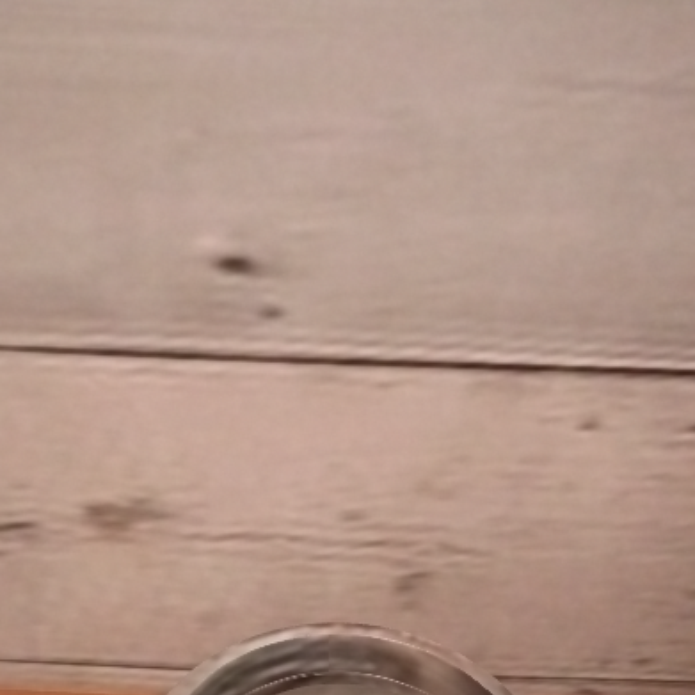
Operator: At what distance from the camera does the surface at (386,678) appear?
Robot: I'd estimate 5.5 in.
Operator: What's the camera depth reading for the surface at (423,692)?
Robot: Its depth is about 5.4 in.
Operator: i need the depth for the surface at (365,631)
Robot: It's roughly 5.5 in from the lens.
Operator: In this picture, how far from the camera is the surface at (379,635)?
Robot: Approximately 5.5 in.
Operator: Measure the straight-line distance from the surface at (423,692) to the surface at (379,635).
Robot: Best guess: 0.5 in.
